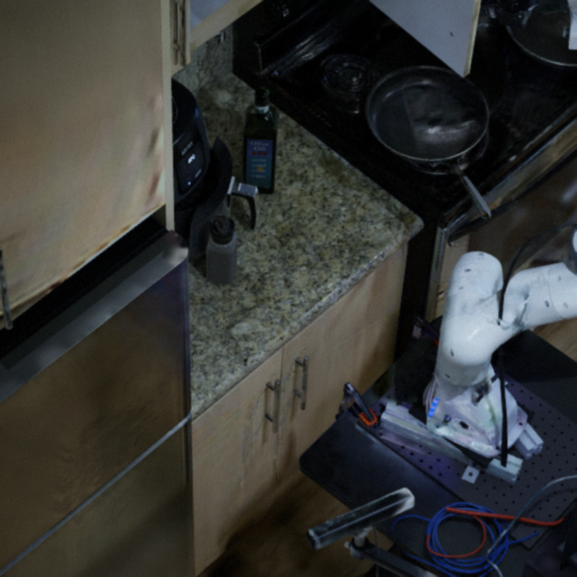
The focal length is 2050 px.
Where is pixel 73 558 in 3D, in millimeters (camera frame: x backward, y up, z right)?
(-3839, -505, -402)

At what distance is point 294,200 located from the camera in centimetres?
456.4

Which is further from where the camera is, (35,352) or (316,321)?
(316,321)

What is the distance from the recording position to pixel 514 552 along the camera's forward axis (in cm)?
419.3

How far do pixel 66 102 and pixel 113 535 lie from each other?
1152 millimetres

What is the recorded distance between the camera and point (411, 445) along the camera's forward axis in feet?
14.17

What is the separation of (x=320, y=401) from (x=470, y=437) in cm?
64.7

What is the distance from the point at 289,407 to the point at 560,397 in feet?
2.15

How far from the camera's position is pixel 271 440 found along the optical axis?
4753 mm

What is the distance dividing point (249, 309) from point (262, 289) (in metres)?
0.06

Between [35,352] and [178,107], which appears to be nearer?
[35,352]

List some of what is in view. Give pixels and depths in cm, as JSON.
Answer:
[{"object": "frying pan", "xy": [440, 121], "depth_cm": 462.3}, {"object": "dark glass oil bottle", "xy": [263, 122], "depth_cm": 438.4}, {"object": "small grey bottle", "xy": [220, 271], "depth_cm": 438.7}]

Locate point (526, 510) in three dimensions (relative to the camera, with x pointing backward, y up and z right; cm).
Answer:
(-423.4, -45.8, 49.0)

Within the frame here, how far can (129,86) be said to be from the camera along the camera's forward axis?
3137mm

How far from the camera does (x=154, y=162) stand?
334.0 centimetres

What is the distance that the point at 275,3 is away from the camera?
14.935 feet

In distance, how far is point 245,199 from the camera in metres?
4.56

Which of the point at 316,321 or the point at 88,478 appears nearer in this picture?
the point at 88,478
